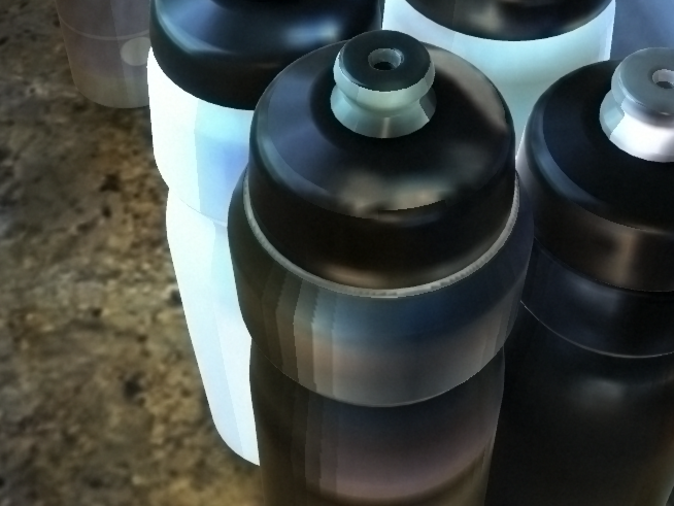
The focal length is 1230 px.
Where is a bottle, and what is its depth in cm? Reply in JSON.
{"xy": [358, 359], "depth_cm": 27.6}
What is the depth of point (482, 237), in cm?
26.8
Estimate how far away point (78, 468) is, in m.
0.479
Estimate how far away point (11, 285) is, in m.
0.539
